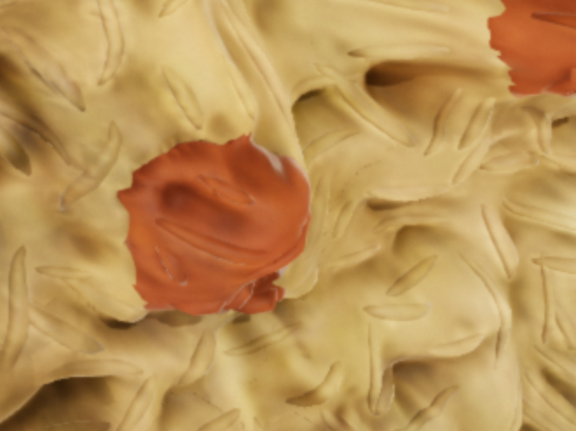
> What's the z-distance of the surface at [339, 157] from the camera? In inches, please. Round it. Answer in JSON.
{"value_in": 4}
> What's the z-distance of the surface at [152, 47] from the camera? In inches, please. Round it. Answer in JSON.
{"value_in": 4}
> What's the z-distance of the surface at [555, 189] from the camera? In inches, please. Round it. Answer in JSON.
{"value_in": 5}
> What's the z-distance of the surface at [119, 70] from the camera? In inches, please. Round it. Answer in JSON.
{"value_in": 4}
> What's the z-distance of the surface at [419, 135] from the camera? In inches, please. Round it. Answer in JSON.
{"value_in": 4}
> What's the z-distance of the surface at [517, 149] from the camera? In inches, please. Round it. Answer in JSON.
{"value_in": 5}
